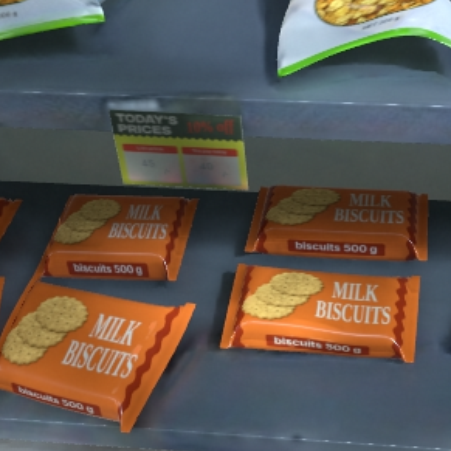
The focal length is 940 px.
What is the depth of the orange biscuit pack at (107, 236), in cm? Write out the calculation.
Actual span: about 15.5 cm
Opposite edges: (53, 235), (187, 239)
Span in the image = sqrt((187 - 53)^2 + (239 - 235)^2) = 134 px
Depth = focal length * actual span / span in the image = 940 * 15.5 / 134 = 108.7 cm
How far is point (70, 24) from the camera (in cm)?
70.2
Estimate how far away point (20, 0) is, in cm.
70.7
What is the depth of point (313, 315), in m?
0.982
